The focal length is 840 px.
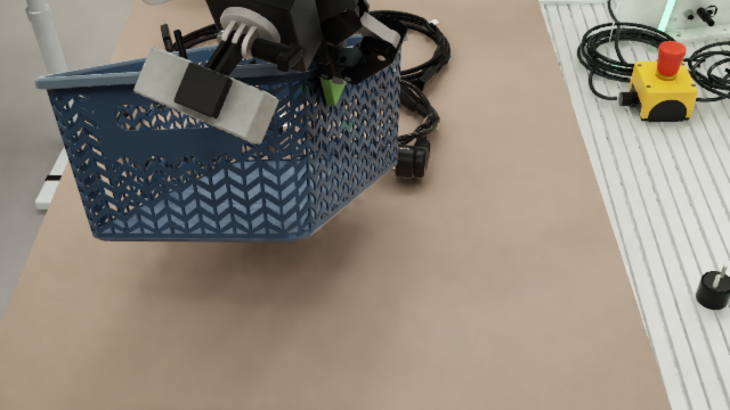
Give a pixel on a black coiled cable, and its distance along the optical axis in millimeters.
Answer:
(443,44), 1081 millimeters

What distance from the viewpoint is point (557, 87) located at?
3.419 ft

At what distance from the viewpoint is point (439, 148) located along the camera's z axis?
3.134 feet

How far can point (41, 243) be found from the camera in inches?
33.61

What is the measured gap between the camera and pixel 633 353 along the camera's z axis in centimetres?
73.2

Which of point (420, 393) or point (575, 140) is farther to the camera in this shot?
point (575, 140)

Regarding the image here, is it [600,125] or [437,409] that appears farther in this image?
[600,125]

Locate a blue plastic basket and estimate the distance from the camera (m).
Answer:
[243, 186], 0.600 m

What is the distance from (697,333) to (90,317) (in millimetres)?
635

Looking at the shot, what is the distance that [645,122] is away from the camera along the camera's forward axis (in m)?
1.198

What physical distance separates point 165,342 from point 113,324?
0.187 feet

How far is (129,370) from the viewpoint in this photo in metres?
0.731

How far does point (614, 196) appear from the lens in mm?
1084

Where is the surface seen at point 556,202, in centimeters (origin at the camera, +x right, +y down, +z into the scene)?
(20.2, -0.3, 88.2)

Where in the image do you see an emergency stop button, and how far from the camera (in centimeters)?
(673,103), 117.4 centimeters

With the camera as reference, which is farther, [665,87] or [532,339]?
[665,87]

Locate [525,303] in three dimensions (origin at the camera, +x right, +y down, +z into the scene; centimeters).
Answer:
(14.9, 9.2, 77.8)

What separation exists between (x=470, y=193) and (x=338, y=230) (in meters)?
0.151

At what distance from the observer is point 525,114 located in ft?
3.283

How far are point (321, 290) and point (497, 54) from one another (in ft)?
1.540
